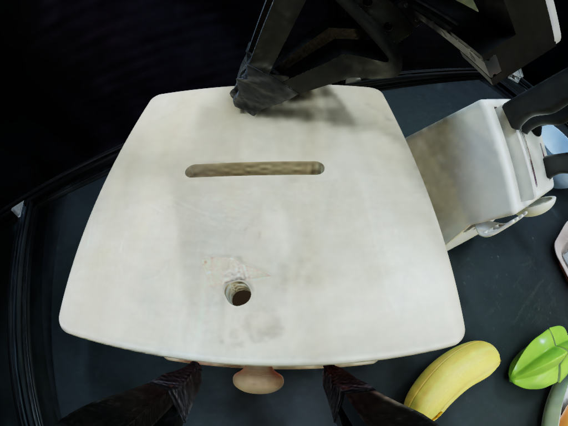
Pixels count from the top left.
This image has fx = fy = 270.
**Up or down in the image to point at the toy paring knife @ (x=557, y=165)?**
Up.

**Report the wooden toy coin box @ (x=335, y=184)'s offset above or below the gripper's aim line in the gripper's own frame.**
Up 0.088 m.

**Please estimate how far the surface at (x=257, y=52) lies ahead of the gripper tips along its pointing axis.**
Around 0.009 m.

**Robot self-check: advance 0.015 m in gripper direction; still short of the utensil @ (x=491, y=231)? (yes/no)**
Yes.

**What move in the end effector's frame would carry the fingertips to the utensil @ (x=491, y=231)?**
Right 0.137 m / up 0.061 m / forward 0.027 m.

